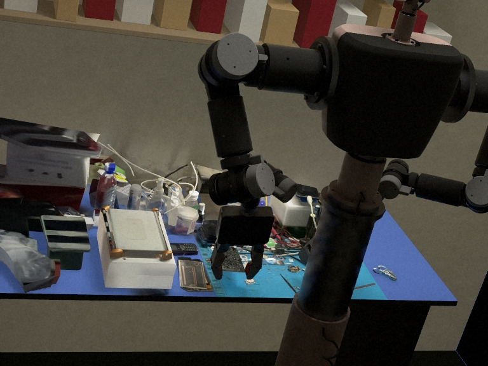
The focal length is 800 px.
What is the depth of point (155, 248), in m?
2.24
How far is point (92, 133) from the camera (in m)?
2.60
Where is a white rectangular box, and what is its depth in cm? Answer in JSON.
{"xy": [125, 258], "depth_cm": 219.5}
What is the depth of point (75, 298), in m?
2.19
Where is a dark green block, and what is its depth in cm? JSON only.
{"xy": [69, 257], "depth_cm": 225.7}
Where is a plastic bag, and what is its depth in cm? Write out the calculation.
Location: (22, 246)
Edge pixels: (10, 270), (37, 248)
Size in pixels = √((37 − 10)² + (270 − 248)²) = 35 px
Physical size ≈ 9.2 cm
Depth = focal length × physical size ÷ size in pixels = 800 × 9.2 ÷ 35 = 210.3 cm
